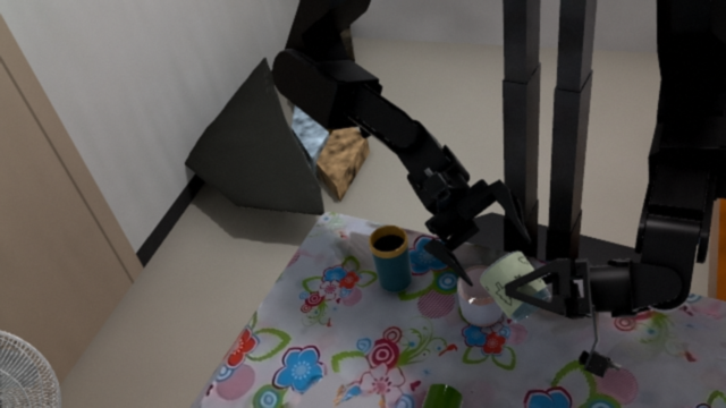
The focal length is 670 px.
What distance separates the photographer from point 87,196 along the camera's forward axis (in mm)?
2058

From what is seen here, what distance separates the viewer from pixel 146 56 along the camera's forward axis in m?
2.243

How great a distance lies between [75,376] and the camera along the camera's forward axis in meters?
2.051

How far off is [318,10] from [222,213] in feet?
5.043

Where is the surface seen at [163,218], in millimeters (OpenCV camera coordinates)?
(-716, 51, 2427)

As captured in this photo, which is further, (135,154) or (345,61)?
(135,154)

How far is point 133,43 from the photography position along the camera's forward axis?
7.131 ft

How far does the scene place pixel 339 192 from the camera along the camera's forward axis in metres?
2.424

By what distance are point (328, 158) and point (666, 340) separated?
166.8 centimetres

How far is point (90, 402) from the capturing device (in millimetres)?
1972

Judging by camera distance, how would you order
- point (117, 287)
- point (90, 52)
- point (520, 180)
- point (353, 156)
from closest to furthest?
1. point (520, 180)
2. point (90, 52)
3. point (117, 287)
4. point (353, 156)

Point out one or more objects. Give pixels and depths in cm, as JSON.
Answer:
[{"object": "teal cup", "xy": [396, 247], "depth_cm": 114.3}, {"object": "brown block", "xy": [347, 142], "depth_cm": 257.0}, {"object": "glass cup", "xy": [500, 274], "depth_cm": 85.4}]

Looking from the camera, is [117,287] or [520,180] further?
[117,287]

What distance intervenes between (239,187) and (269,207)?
15.9cm

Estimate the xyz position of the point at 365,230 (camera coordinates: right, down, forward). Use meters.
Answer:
(0.005, 0.050, 1.264)

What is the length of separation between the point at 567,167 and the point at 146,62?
1530 mm

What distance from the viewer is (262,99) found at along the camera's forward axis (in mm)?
2704

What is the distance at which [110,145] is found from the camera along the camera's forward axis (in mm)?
2127
